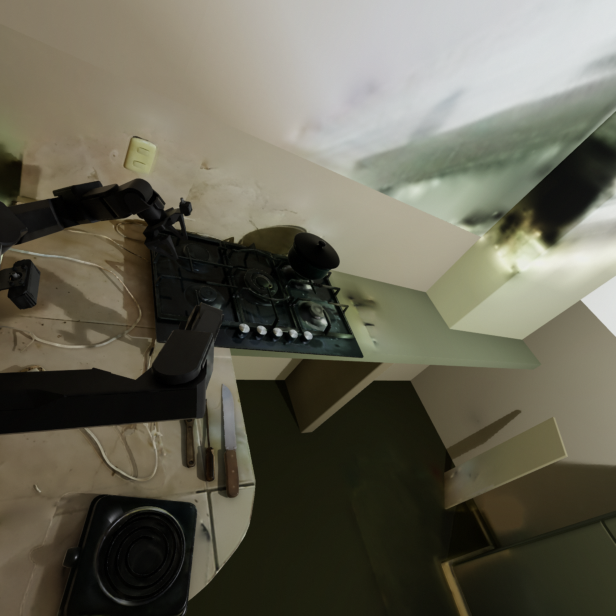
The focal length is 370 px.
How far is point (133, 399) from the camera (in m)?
0.606
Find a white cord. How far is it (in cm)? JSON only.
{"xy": [153, 432], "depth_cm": 90.7}
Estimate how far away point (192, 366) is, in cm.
65.0
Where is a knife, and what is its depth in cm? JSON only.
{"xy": [228, 456], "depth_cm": 99.7}
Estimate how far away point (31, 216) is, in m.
0.889
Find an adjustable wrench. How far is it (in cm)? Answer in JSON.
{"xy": [190, 432], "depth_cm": 99.0}
